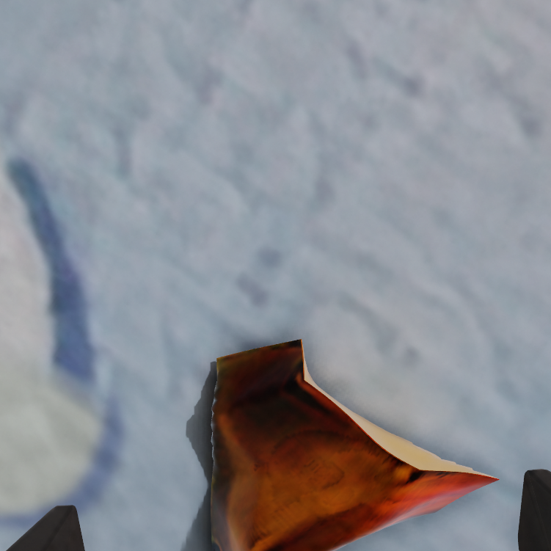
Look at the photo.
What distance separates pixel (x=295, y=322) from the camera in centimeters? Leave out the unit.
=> 15.0
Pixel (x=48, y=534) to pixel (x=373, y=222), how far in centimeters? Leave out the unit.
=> 8.3
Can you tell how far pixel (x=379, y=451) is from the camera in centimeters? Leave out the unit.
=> 12.5
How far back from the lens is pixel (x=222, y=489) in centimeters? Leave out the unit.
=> 14.7
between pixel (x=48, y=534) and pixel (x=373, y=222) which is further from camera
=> pixel (x=373, y=222)
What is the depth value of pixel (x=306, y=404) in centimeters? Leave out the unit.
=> 13.2
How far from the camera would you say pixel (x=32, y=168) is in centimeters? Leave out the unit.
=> 14.6
